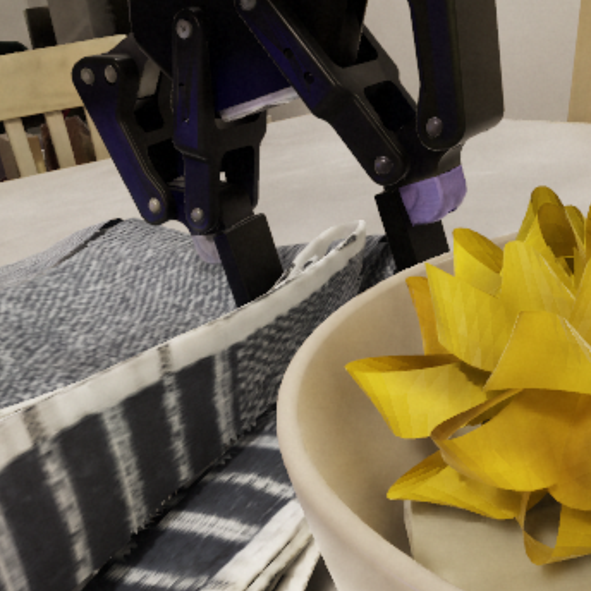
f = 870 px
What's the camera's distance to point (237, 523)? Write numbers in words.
One hundred ninety-eight millimetres
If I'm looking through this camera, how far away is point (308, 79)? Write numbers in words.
Two hundred thirty-four millimetres
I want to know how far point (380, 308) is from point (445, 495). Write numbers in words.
Forty-five millimetres
